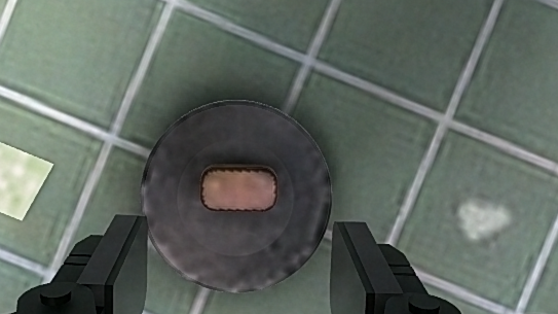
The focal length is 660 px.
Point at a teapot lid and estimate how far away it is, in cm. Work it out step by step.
Pixel: (209, 172)
Edges: (235, 100), (235, 293)
Apparent size = 293 - 100 = 193 px
Actual size ~ 6.0 cm
Distance = focal length * actual size / apparent size = 660 * 6.0 / 193 = 20.5 cm
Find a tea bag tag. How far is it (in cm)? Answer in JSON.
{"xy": [14, 180], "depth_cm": 21.6}
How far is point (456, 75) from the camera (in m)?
0.217
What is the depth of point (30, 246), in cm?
21.8
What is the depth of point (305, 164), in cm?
20.3
